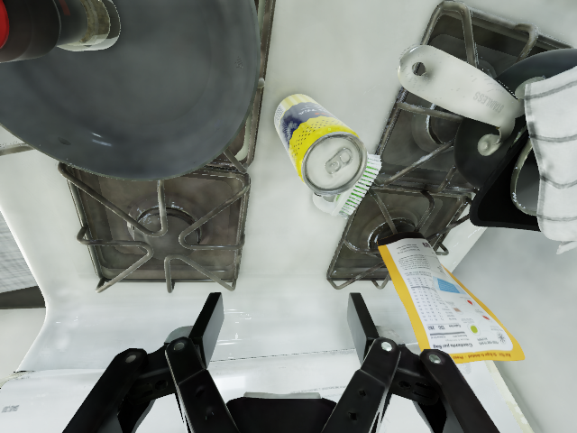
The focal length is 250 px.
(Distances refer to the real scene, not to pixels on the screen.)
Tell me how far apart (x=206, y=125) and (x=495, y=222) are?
1.112 feet

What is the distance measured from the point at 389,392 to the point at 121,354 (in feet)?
0.394

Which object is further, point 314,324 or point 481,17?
point 314,324

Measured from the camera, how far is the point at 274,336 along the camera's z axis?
0.457 metres

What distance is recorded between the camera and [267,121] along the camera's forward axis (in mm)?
309

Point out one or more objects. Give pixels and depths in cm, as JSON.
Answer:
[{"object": "food pouch", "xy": [418, 264], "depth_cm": 36.3}, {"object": "grate", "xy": [372, 251], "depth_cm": 42.3}]

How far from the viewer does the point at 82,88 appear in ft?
0.696

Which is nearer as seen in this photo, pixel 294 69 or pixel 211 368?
pixel 294 69

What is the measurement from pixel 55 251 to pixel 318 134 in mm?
401

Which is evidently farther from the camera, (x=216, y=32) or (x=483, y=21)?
(x=483, y=21)

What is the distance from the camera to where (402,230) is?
454 millimetres

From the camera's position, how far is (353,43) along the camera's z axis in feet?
0.912

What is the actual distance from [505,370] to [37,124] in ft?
2.481

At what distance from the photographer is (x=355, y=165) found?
20.3cm

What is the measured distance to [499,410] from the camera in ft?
1.348

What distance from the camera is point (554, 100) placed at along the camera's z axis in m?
0.198

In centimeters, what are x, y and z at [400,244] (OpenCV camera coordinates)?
(17.5, 4.3, 39.3)

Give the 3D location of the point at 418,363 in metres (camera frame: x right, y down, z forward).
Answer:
(0.057, 0.064, 0.109)
